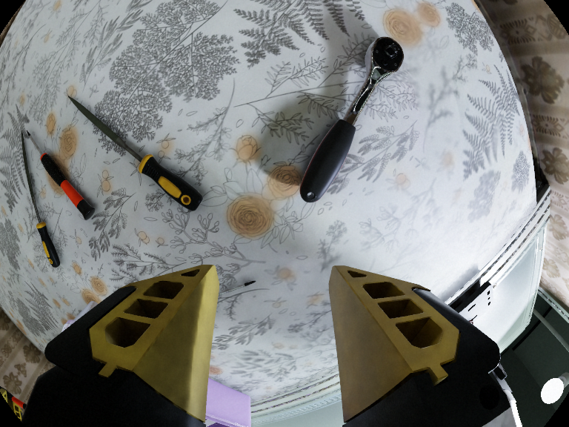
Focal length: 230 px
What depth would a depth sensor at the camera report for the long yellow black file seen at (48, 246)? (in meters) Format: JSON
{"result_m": 0.176}

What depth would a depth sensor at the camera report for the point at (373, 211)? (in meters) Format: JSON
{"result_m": 0.196}

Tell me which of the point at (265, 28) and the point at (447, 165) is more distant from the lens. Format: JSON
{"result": "point at (447, 165)"}

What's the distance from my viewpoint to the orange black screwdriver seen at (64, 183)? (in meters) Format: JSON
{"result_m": 0.154}

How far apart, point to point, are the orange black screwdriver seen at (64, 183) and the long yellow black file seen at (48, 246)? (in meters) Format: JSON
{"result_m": 0.103}

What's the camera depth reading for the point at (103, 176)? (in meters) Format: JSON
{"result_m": 0.167}

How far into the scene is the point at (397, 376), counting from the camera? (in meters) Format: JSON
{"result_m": 0.035}

